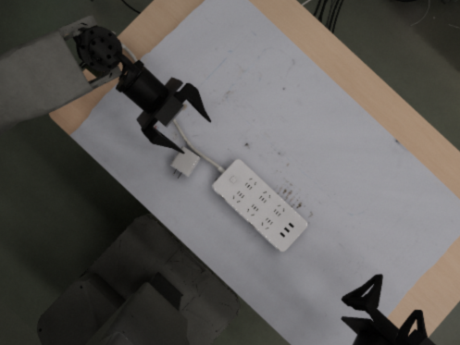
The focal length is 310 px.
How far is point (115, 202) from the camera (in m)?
1.357
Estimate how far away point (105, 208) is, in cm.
135.5
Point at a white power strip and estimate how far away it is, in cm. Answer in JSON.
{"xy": [239, 176], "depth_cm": 67.5}
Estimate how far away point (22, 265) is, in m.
1.335
